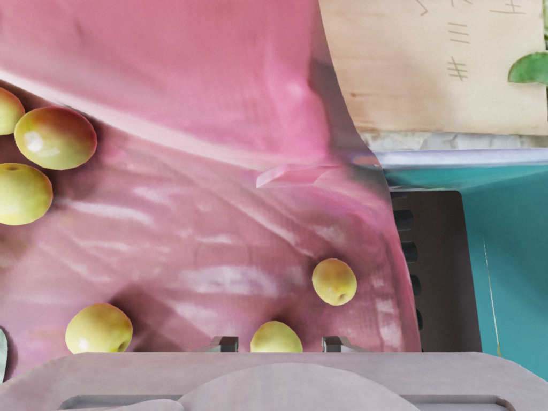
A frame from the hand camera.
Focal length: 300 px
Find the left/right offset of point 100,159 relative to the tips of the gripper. Left: 0.127 metres
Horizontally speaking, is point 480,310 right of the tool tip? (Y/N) Y
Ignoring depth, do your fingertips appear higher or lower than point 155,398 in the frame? Higher
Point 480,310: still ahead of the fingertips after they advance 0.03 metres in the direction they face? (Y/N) Y
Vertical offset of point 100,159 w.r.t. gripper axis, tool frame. Up: 0.123 metres
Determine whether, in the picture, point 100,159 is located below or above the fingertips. Above
